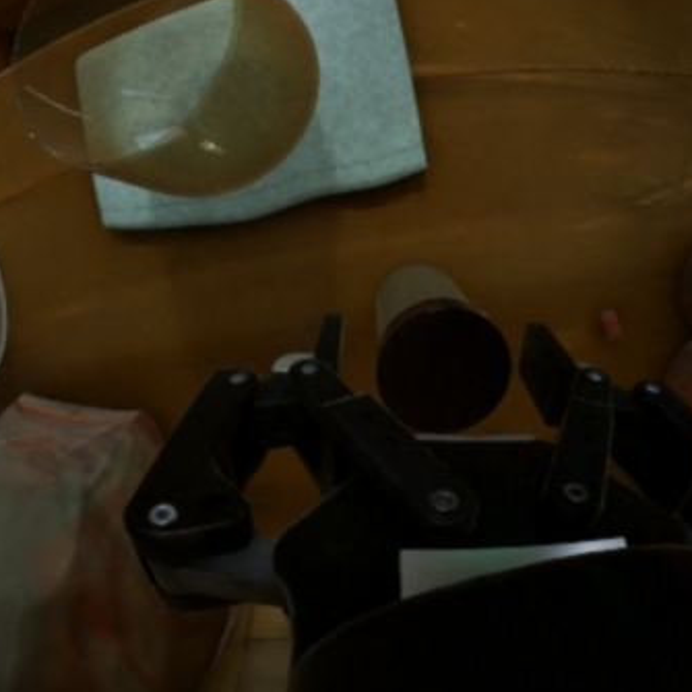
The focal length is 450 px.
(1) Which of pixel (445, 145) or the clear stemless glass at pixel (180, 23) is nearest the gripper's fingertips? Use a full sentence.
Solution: Of pixel (445, 145) and the clear stemless glass, the one with less distance to the fingertips is pixel (445, 145).
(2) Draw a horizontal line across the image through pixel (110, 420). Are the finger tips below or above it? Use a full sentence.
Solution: The finger tips appear above pixel (110, 420) in the image.
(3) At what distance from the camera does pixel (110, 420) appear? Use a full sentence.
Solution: Pixel (110, 420) is at a depth of 233 millimeters.
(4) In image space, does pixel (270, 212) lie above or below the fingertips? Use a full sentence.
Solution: Pixel (270, 212) appears above the fingertips in the photo.
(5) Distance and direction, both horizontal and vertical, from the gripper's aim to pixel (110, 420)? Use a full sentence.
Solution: Pointing the fingers straight at pixel (110, 420) calls for a shift of 171 millimeters to the left and 71 millimeters down.
